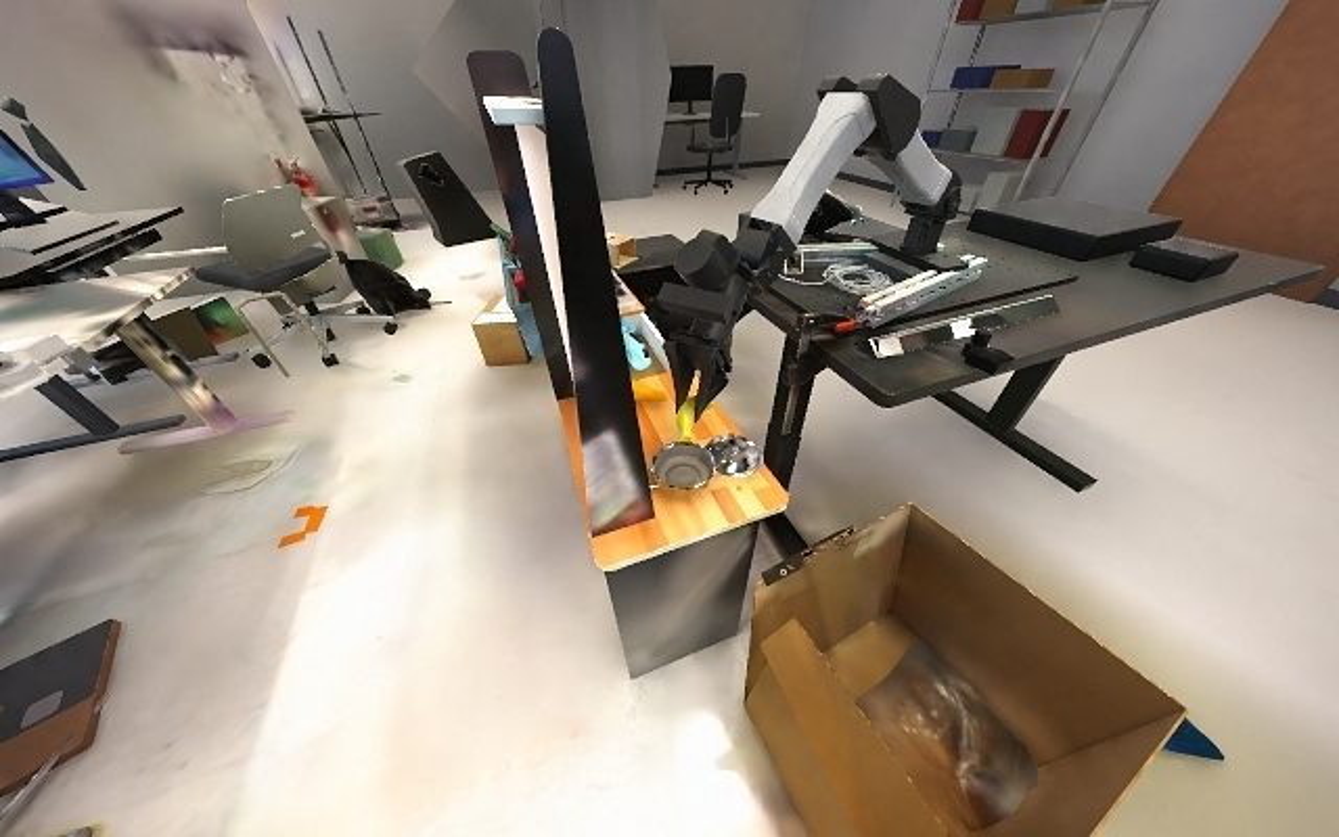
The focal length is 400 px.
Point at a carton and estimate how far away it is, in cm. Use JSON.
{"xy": [856, 655], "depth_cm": 94.2}
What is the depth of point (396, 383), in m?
1.866
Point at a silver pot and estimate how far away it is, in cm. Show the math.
Location: (685, 459)
Edges: (653, 461), (713, 475)
Size in the image = √((713 - 653)² + (475 - 461)²) = 62 px
True size ≈ 9.8 cm
Depth = focal length × true size / size in the image = 400 × 9.8 / 62 = 63.2 cm
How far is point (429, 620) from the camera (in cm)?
103.3
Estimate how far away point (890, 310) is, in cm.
69.7
